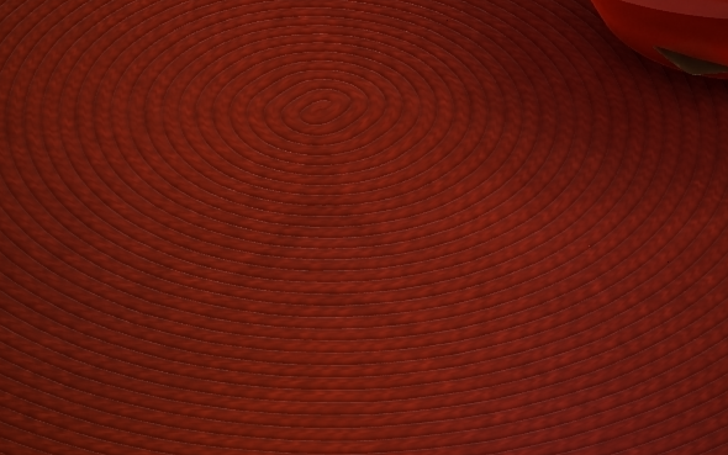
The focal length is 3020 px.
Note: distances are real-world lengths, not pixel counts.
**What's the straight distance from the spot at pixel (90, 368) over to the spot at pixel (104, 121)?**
4.2 in

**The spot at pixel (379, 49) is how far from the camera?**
33.2 in

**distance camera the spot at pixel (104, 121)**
32.1 in

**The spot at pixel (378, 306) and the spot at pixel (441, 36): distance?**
5.0 in

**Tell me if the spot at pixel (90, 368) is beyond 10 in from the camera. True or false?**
true

